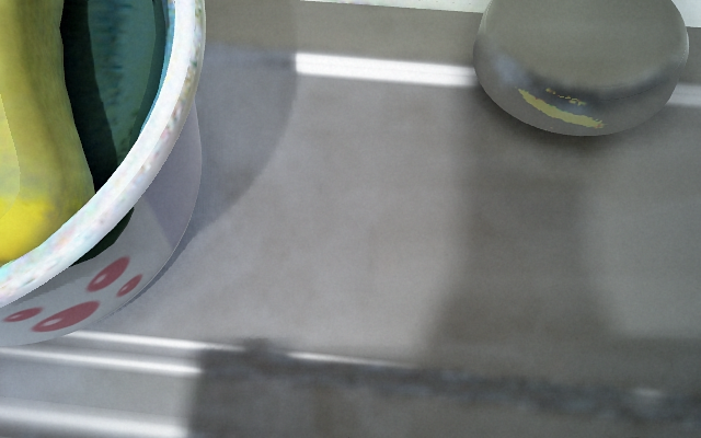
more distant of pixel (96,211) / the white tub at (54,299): white tub at (54,299)
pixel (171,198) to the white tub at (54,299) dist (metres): 0.028
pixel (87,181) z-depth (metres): 0.119
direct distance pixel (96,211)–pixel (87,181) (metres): 0.010
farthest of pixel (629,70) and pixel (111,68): pixel (629,70)
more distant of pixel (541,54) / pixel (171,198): pixel (541,54)
